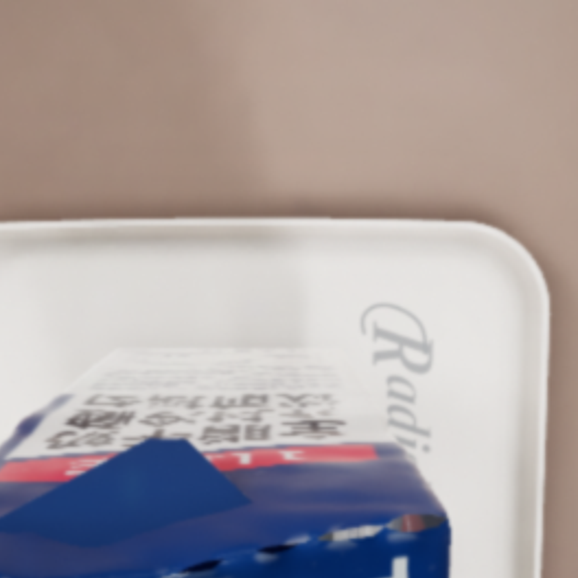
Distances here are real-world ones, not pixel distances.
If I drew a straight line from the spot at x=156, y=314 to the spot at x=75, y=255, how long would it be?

roughly 4 centimetres

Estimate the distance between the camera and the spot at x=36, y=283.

roughly 33 centimetres

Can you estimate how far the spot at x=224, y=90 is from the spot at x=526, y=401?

roughly 15 centimetres

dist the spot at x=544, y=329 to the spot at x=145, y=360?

roughly 14 centimetres

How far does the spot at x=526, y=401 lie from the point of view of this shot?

roughly 34 centimetres

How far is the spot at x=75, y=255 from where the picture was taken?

roughly 33 centimetres

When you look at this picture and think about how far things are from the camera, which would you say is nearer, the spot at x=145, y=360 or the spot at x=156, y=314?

the spot at x=145, y=360

